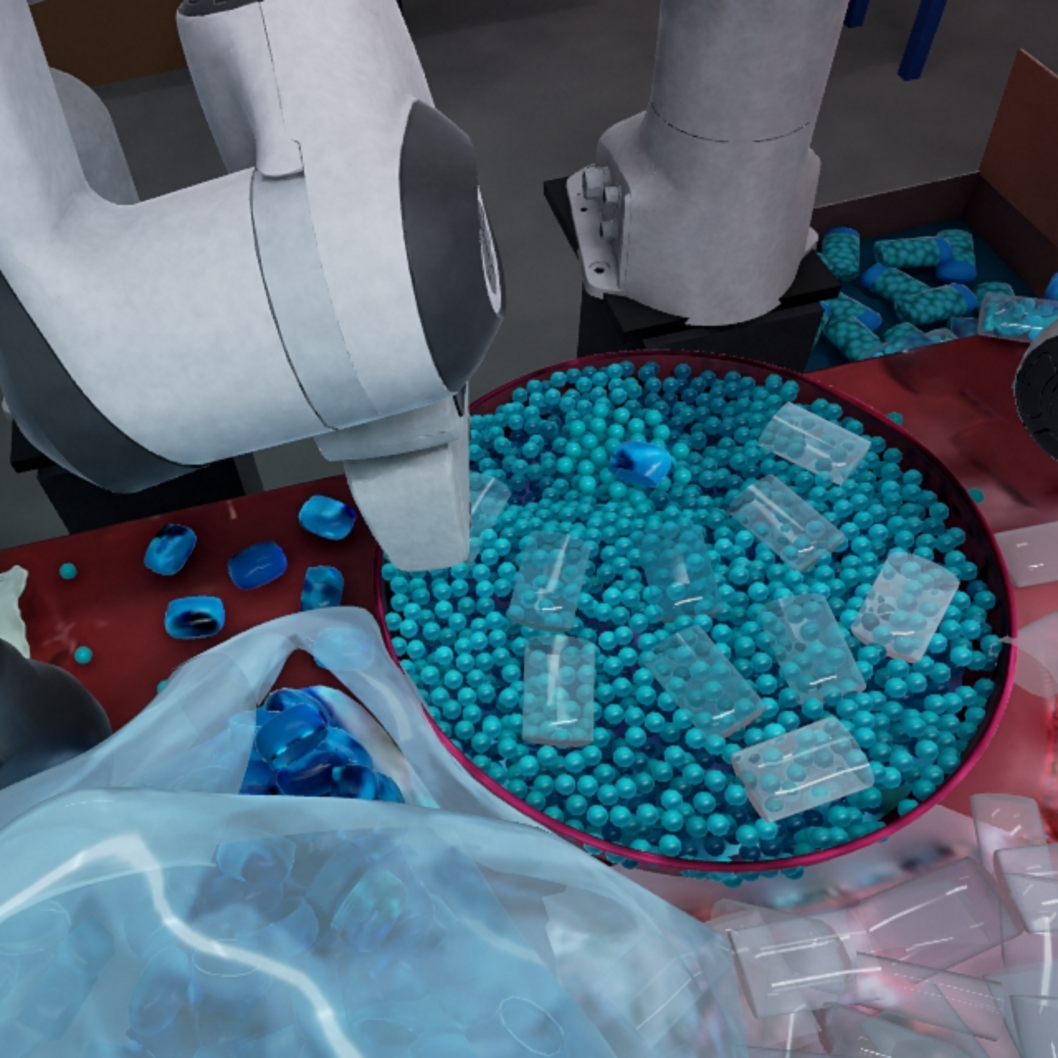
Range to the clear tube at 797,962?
404 millimetres
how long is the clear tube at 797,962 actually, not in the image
55 millimetres
